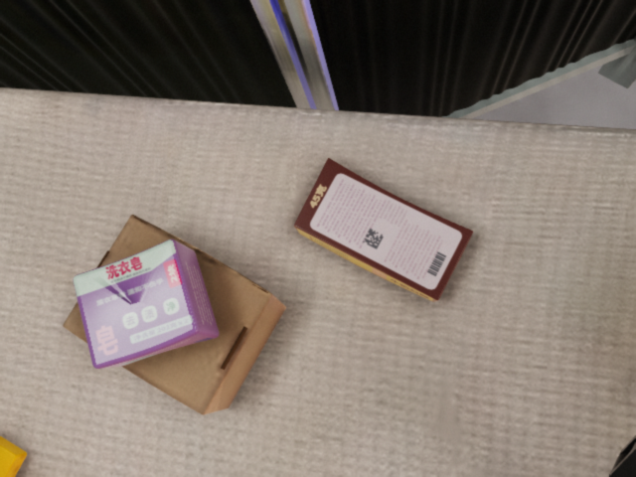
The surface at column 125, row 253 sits 42.6 cm from the camera.
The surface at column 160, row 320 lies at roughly 37.1 cm from the camera.
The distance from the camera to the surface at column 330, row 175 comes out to 45.2 cm.
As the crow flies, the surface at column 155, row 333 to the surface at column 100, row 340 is 3.4 cm.
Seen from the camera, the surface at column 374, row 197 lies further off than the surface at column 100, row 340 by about 7.2 cm.
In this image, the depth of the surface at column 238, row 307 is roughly 40.9 cm.
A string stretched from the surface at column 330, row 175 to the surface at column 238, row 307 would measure 11.6 cm.
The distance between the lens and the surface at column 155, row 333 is 37.0 cm.
